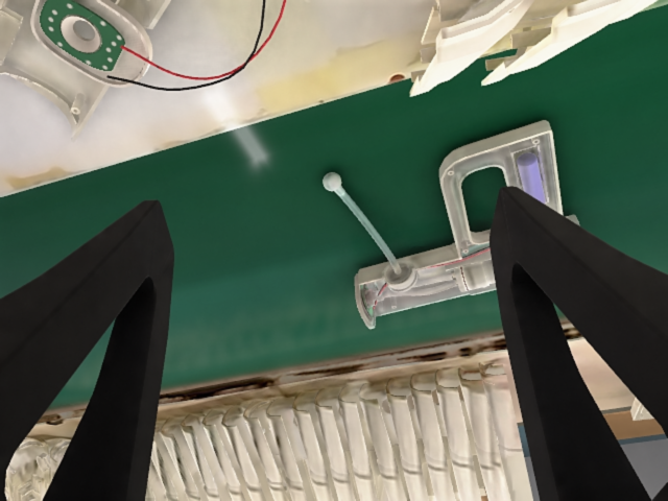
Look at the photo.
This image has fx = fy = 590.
Q: From the camera, how far is the surface at (x=9, y=183), in inches? Round it.
A: 16 inches
Q: From the camera, how far is the surface at (x=253, y=162), in inches? Round it.
A: 18 inches
Q: From the camera, how far is the surface at (x=581, y=407), in inches? Round it.
A: 4 inches
Q: From the camera, how far is the surface at (x=391, y=225), in inches? Round it.
A: 21 inches
Q: From the camera, how far is the surface at (x=585, y=252), in inches? Round it.
A: 3 inches
